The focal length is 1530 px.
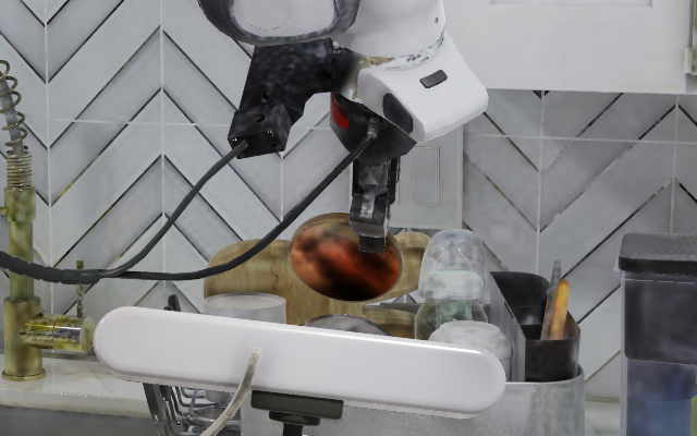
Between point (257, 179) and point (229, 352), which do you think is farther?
point (257, 179)

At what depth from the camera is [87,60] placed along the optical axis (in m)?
1.83

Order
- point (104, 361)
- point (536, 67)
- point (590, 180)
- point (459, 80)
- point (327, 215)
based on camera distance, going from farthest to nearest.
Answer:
point (590, 180)
point (536, 67)
point (327, 215)
point (459, 80)
point (104, 361)

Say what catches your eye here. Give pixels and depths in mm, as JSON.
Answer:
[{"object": "round coaster", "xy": [331, 270], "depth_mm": 1292}, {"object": "brass faucet", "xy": [23, 358], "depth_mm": 1788}, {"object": "dispenser lid", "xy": [656, 249], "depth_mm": 1227}, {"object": "faucet handle", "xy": [81, 326], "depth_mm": 1764}, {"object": "thin grey rod", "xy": [558, 273], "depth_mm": 1455}]

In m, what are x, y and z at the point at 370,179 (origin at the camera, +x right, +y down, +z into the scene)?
(0.017, -0.029, 1.165)

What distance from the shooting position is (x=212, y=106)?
180.2cm

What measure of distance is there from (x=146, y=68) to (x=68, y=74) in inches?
4.00

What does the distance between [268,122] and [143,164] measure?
76.5cm

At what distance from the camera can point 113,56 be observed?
182.4 centimetres

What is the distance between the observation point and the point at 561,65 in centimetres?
136.7

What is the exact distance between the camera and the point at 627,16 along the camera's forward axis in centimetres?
134.6

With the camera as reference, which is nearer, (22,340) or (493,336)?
(493,336)

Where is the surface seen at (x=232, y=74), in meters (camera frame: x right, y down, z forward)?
(-0.135, -0.167, 1.790)

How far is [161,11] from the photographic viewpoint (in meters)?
1.80

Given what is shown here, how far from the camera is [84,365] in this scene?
186.5cm

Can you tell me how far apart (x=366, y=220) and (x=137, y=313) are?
531 millimetres

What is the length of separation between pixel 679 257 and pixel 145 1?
0.84 m

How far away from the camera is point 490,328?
1.42 metres
